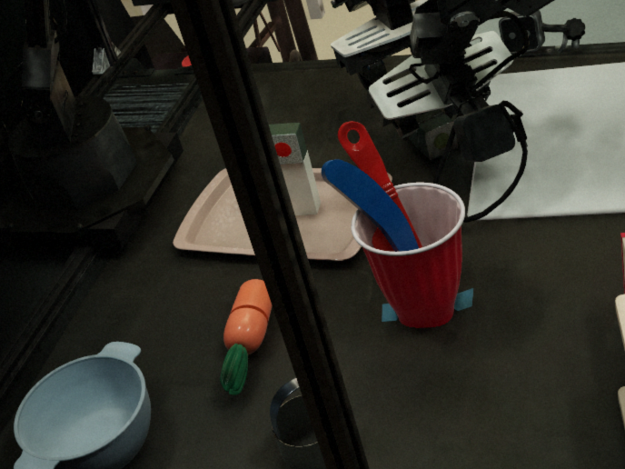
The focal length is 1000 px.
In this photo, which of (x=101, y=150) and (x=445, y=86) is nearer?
(x=445, y=86)

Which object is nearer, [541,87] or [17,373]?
[17,373]

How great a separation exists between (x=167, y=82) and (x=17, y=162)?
360mm

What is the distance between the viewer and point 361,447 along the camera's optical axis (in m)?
0.633

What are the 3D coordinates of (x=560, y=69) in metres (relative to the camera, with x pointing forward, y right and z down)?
(1.201, 0.293, -0.195)

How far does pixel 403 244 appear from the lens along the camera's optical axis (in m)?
0.897

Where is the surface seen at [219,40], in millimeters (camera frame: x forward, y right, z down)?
(441, -41, -85)

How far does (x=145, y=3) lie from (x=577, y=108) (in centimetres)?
75.2

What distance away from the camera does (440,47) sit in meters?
0.942

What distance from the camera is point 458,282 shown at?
901mm

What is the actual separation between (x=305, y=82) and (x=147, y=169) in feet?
0.921

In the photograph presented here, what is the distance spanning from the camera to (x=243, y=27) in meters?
1.466

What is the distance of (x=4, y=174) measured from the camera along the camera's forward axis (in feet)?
3.811

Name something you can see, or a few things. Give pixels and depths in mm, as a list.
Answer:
- light blue bowl (101, 418): 919 mm
- orange carrot (253, 326): 924 mm

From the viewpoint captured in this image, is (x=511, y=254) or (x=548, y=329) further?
(x=511, y=254)

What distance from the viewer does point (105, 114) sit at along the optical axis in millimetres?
1125

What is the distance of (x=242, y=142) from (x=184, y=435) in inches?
18.53

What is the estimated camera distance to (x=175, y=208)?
3.818 ft
